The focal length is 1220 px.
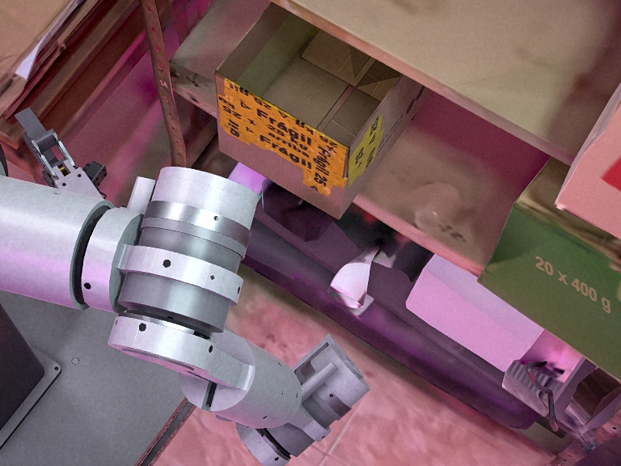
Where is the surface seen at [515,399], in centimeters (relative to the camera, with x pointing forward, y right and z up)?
(221.4, 37.1, -30.1)

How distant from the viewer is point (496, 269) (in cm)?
170.9

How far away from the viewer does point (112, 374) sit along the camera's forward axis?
6.780 ft

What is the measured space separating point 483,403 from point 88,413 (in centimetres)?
71.2

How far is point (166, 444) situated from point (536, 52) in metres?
1.052

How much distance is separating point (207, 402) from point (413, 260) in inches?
46.74

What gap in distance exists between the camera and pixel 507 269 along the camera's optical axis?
1.689 metres

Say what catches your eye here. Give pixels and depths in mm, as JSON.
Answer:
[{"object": "funnel", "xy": [354, 274], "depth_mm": 2208}]

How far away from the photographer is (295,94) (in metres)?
1.878

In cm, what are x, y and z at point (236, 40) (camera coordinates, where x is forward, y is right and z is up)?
(192.2, -11.6, 30.3)

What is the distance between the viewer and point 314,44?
6.258ft

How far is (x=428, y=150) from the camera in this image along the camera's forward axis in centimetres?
188.3

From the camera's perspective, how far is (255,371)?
108.2 cm

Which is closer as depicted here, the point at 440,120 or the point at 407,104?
the point at 407,104

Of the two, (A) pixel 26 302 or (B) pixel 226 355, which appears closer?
(B) pixel 226 355

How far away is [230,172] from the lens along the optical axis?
2.311 m

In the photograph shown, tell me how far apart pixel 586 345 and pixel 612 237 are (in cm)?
29.8

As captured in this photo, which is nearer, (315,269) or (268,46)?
(268,46)
